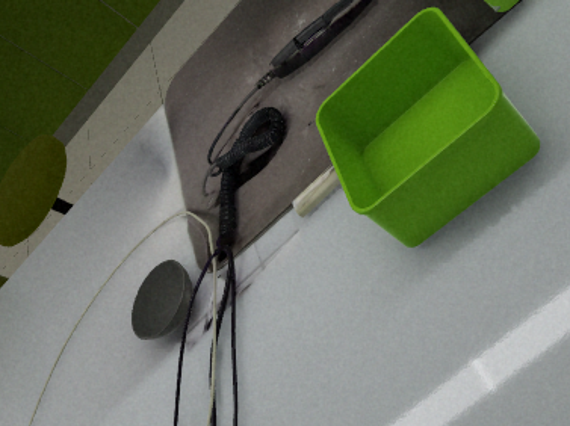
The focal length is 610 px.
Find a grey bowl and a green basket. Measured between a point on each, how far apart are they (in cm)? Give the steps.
Grey bowl: at (159, 317), depth ≈ 67.6 cm
Green basket: at (418, 109), depth ≈ 53.7 cm
Difference across the image ≈ 33.0 cm
Depth difference = 67.6 - 53.7 = 13.9 cm
Total distance = √(difference across the image² + depth difference²) = √(33.0² + 13.9²) = 35.8 cm
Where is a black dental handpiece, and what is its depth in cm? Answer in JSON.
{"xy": [313, 32], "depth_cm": 64.8}
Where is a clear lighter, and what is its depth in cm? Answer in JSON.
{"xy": [304, 201], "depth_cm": 58.0}
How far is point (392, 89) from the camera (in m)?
0.53
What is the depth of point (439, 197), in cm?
44.8
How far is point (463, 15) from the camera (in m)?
0.55
